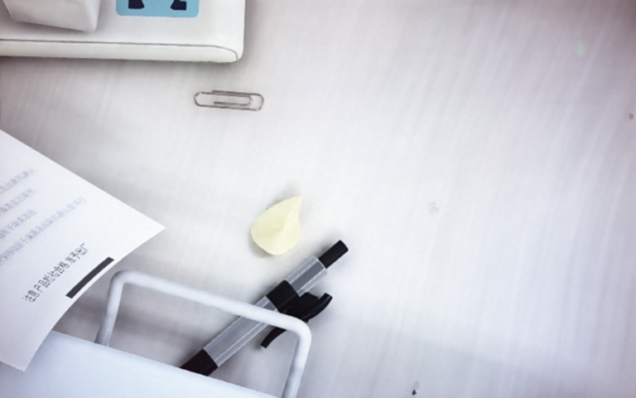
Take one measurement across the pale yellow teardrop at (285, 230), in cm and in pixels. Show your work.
Actual span ≈ 1.9 cm
Edge pixels: (270, 207), (294, 244)
Span in pixels = sqrt((294 - 270)^2 + (244 - 207)^2) = 44 px
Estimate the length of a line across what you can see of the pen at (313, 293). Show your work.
Actual span ≈ 2.0 cm
Edge pixels: (295, 270), (325, 307)
Span in pixels = sqrt((325 - 295)^2 + (307 - 270)^2) = 48 px
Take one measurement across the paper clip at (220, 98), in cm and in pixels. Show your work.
Actual span ≈ 3.0 cm
Edge pixels: (194, 97), (264, 102)
Span in pixels = sqrt((264 - 194)^2 + (102 - 97)^2) = 70 px
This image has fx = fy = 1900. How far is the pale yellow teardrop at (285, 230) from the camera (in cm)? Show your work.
Distance from the camera = focal length * actual span / span in pixels = 1900 * 1.9 / 44 = 82.0 cm
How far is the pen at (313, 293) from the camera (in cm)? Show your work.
Distance from the camera = focal length * actual span / span in pixels = 1900 * 2.0 / 48 = 79.2 cm
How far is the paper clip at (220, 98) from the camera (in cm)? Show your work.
Distance from the camera = focal length * actual span / span in pixels = 1900 * 3.0 / 70 = 81.4 cm
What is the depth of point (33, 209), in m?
0.76
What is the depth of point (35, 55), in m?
0.83
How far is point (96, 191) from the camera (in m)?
0.77
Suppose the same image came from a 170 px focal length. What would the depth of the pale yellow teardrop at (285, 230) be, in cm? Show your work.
Distance from the camera = focal length * actual span / span in pixels = 170 * 1.9 / 44 = 7.3 cm
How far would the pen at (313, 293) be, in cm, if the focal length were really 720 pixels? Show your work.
Distance from the camera = focal length * actual span / span in pixels = 720 * 2.0 / 48 = 30.0 cm
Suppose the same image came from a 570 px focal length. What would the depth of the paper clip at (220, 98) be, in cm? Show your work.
Distance from the camera = focal length * actual span / span in pixels = 570 * 3.0 / 70 = 24.4 cm
